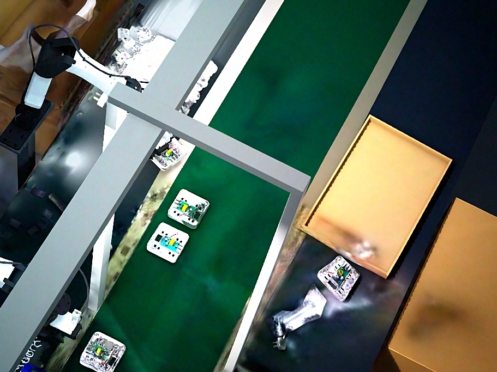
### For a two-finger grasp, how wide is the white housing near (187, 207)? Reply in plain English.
The white housing near (187, 207): about 0.10 m.

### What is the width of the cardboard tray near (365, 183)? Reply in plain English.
I'd estimate 0.30 m.

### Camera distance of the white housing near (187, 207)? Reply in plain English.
Looks like 3.69 m.

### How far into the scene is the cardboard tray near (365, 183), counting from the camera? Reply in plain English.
I'd say 3.81 m.

